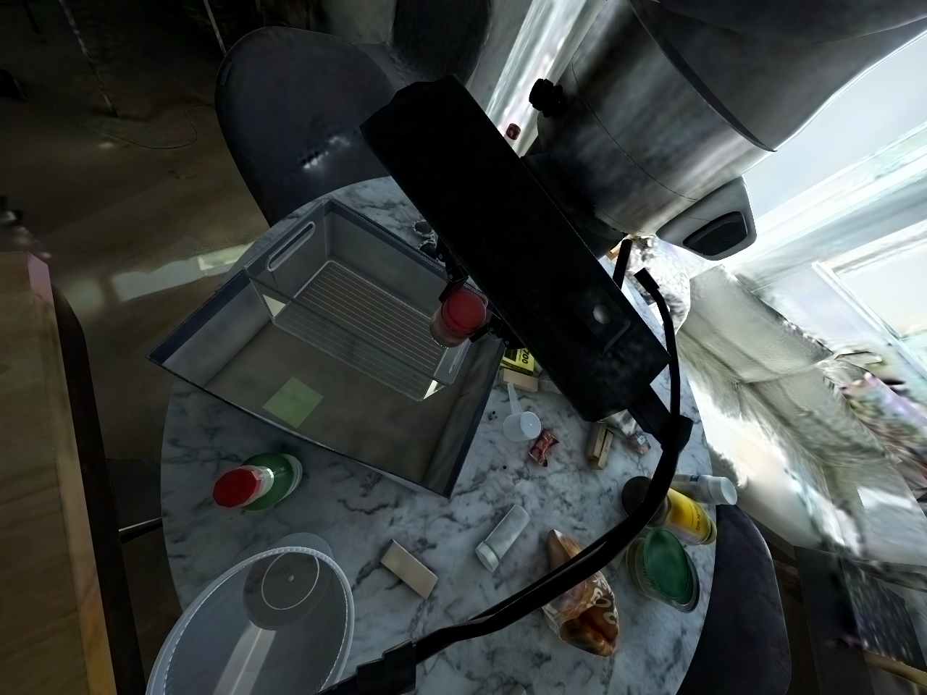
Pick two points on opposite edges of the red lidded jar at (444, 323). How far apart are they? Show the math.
Real size ≈ 4.4 cm
Edges: (435, 312), (461, 343)
Size in pixels = √((461 − 435)² + (343 − 312)²) = 40 px
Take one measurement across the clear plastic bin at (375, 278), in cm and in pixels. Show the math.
Real size ≈ 26.2 cm
Edges: (271, 241), (461, 363)
Size in pixels = √((461 − 271)² + (363 − 241)²) = 226 px
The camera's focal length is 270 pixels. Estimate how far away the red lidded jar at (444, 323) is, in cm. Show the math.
Distance = focal length × real size ÷ size in pixels = 270 × 4.4 ÷ 40 = 29.7 cm
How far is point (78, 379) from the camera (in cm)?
36.3
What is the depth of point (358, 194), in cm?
53.1
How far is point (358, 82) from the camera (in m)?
0.650
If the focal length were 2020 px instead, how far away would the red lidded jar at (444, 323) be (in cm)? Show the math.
Distance = focal length × real size ÷ size in pixels = 2020 × 4.4 ÷ 40 = 222.2 cm
